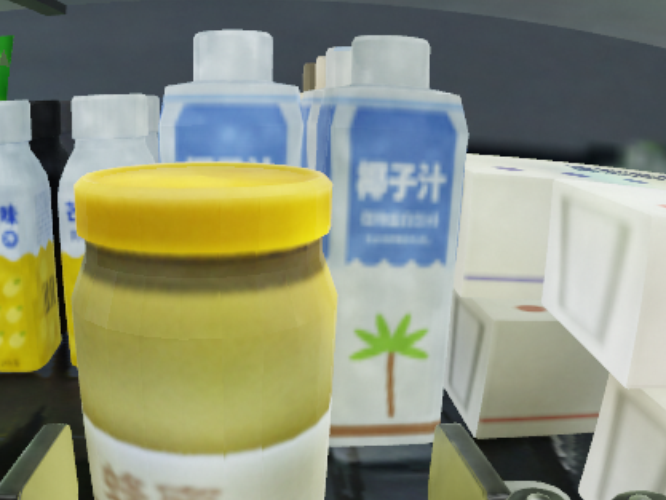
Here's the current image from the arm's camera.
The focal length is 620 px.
Q: If you stretched a string from the spot at column 612, row 288 straight to the drink bottle near column 15, row 289, how long would it be?
A: ~24.8cm.
Q: Q: distance between the spot at column 101, row 398 and the honey jar near column 178, row 373?
A: ~2.4cm.
Q: How much more remote from the camera is the spot at column 261, row 104 than the honey jar near column 178, row 373?
A: ~7.6cm.
Q: Not the pixel distance, the real one: how far is the spot at column 261, row 104 from the spot at column 138, row 497?
A: ~12.9cm.
